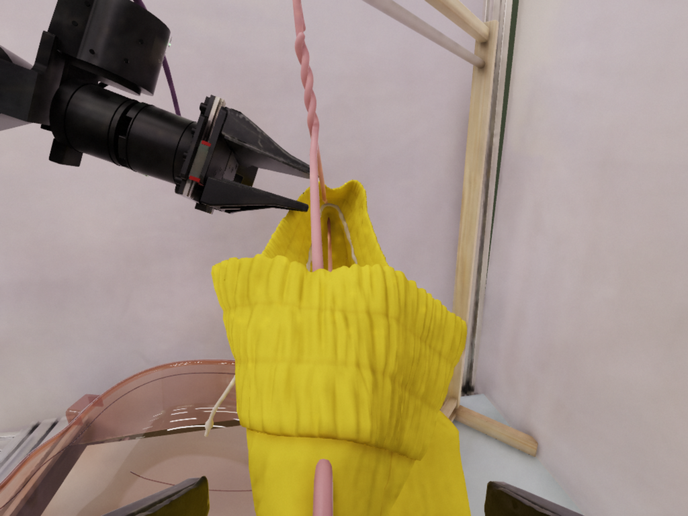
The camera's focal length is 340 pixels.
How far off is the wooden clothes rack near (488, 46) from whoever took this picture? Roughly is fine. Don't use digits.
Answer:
forty-three centimetres
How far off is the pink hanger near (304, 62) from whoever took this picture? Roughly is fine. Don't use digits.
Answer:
eighteen centimetres
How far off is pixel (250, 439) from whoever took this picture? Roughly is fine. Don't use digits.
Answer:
nine centimetres
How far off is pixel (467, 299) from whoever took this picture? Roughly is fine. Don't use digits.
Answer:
fifty-four centimetres
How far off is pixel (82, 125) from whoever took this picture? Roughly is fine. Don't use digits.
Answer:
twenty-six centimetres
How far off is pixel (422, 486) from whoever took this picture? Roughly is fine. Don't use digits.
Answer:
twenty-four centimetres
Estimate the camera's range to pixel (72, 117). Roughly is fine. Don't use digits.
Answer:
twenty-six centimetres
